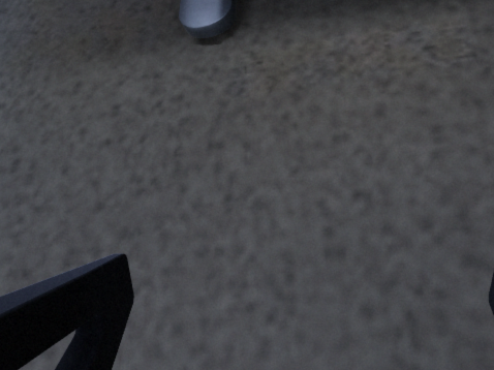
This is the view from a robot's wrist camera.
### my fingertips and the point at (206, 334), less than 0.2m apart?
no

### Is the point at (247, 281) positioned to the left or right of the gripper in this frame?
left

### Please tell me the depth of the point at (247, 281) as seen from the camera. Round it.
about 0.37m

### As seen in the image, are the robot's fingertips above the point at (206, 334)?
yes

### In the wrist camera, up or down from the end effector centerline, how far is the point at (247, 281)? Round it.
0.18m down

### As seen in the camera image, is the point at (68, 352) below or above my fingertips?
below

